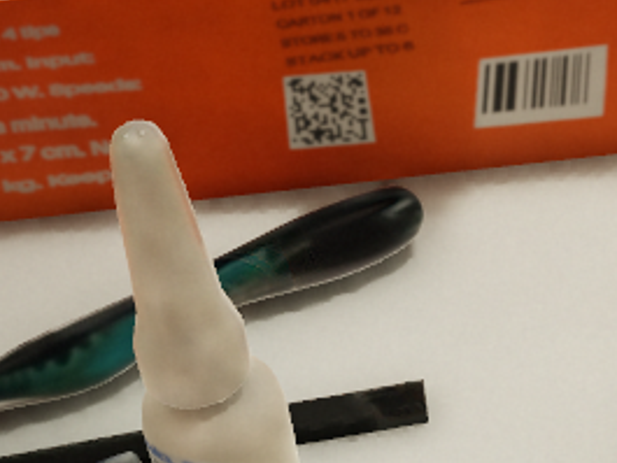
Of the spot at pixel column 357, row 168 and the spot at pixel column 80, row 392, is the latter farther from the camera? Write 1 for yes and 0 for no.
0
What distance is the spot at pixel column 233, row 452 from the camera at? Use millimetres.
Roughly 194 millimetres
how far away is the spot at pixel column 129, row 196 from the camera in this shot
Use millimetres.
Roughly 172 millimetres
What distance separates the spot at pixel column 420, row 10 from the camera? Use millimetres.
Roughly 311 millimetres
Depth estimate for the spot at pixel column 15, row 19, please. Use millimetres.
Roughly 311 millimetres
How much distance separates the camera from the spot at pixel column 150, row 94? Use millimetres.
Roughly 325 millimetres
